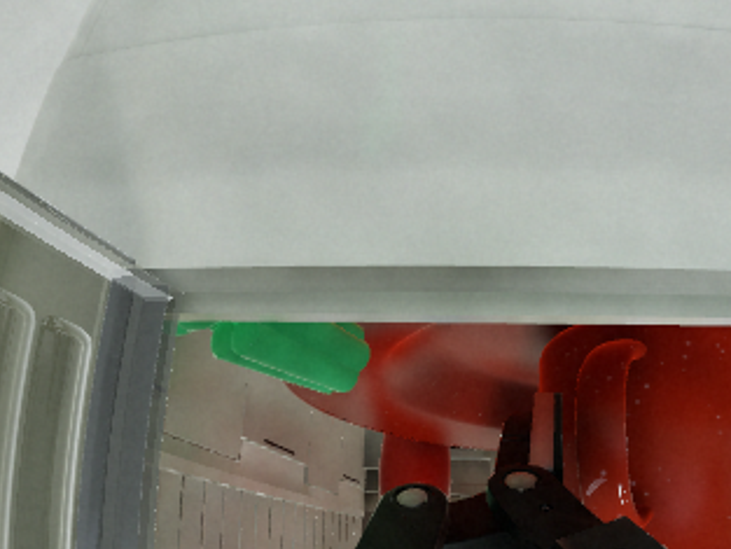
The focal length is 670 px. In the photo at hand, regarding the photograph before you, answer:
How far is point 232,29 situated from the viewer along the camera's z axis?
0.389 feet

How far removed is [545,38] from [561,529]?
0.257 feet

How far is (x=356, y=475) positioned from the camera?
346mm

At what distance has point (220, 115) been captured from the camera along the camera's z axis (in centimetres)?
11.0

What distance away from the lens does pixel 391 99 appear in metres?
0.103

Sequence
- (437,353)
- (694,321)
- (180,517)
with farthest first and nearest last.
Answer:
(437,353) → (180,517) → (694,321)

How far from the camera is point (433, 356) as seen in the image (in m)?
0.245

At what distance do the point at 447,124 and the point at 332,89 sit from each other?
20 mm

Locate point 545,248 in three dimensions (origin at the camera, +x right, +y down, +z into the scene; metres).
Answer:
(0.024, -0.004, 0.088)

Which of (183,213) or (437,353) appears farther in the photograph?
(437,353)

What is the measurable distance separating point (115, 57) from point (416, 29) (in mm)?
59

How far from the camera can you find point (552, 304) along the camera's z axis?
0.094 m

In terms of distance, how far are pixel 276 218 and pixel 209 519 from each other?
0.401 ft

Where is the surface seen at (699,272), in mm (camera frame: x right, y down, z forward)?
(45, -1, 83)

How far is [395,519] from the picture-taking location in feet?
0.335

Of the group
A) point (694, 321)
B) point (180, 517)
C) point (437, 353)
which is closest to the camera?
point (694, 321)

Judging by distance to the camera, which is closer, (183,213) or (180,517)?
(183,213)

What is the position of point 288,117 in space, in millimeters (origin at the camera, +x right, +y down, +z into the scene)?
(-13, -25, 106)

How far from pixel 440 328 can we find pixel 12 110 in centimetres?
57.5

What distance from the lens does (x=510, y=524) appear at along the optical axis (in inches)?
3.94

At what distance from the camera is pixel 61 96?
122 mm

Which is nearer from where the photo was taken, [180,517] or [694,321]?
[694,321]

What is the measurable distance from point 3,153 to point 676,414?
0.626 metres
